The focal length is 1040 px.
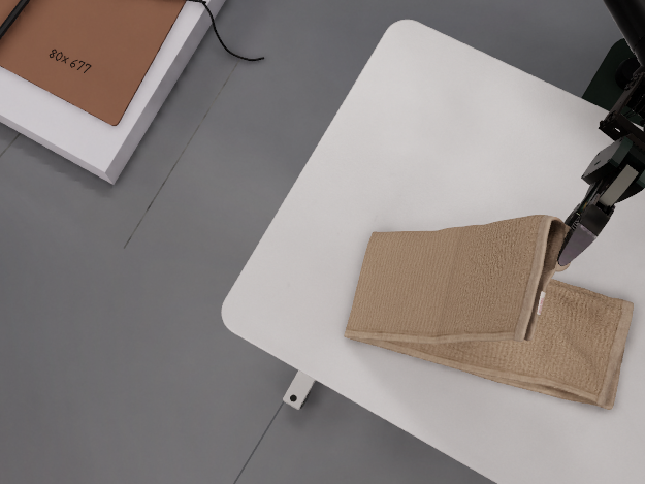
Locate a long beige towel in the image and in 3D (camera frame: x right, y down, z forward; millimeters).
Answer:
[524, 337], at (238, 113, 1246)

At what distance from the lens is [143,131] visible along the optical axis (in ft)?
8.215

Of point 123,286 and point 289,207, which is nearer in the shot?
point 289,207

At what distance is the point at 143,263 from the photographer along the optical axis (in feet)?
7.987

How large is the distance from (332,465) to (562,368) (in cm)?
88.7

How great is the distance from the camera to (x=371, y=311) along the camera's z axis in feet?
5.045

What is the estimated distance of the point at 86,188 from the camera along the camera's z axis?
8.159 ft

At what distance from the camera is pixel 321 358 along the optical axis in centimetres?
157.2

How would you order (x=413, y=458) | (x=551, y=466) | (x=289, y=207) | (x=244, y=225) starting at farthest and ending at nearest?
(x=244, y=225) > (x=413, y=458) > (x=289, y=207) > (x=551, y=466)

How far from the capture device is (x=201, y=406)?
7.694 ft

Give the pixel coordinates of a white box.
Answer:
[109,146]

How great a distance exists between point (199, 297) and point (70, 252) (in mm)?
335

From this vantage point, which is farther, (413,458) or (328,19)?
(328,19)

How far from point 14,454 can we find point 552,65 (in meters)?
1.563

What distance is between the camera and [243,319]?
159.2 centimetres

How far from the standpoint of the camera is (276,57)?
2.560 meters

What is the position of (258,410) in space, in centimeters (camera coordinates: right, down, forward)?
(-14.5, 37.9, 233.9)

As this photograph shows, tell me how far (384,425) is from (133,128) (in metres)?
0.901

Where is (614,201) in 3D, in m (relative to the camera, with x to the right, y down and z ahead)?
(0.349, -0.049, 1.266)
